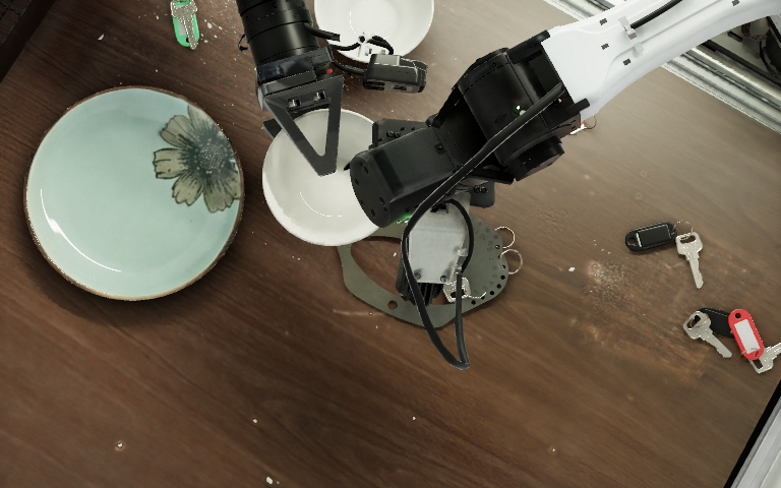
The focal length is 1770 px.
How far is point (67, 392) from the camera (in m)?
1.60
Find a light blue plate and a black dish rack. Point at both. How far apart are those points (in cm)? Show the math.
Light blue plate: pixel (104, 214), depth: about 162.6 cm
Black dish rack: pixel (10, 41), depth: about 159.7 cm
Gap across the image: about 17.5 cm
Depth gap = 162.6 - 159.7 = 2.9 cm
Straight-line distance = sqrt(gap across the image^2 + depth gap^2) = sqrt(17.5^2 + 2.9^2) = 17.7 cm
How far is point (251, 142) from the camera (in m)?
1.66
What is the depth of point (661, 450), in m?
1.62
